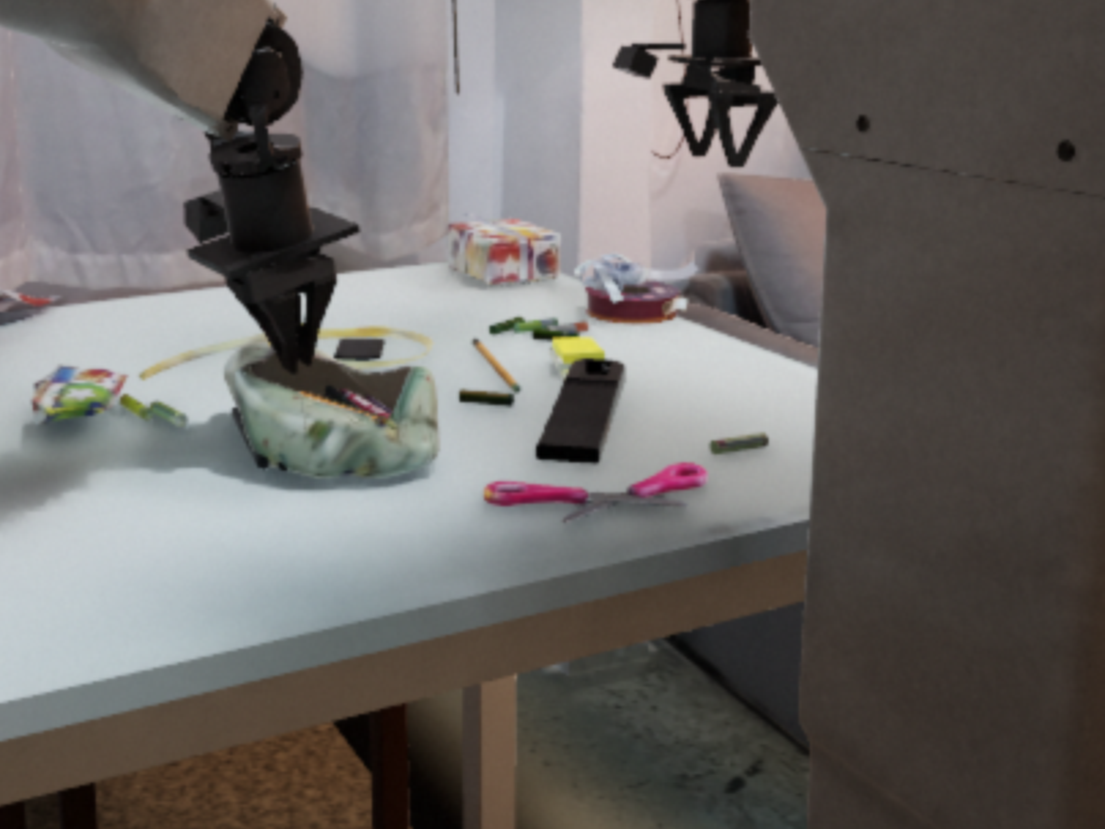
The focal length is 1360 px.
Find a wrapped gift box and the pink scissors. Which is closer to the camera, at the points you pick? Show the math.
Wrapped gift box: at (507, 244), depth: about 145.7 cm
Pink scissors: at (690, 471), depth: about 92.0 cm
Depths: 92.0 < 145.7
Closer: pink scissors
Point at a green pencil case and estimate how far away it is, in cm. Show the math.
Pixel: (313, 444)
Edge pixels: (238, 408), (437, 420)
Size in pixels = sqrt((437 - 238)^2 + (420 - 408)^2) = 199 px
Actual size: about 13.6 cm
Distance = focal length * actual size / size in pixels = 1360 * 13.6 / 199 = 92.9 cm
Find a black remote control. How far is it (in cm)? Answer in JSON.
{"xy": [586, 409], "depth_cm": 102.3}
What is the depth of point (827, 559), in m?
0.653
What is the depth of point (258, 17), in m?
0.834
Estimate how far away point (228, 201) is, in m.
0.916
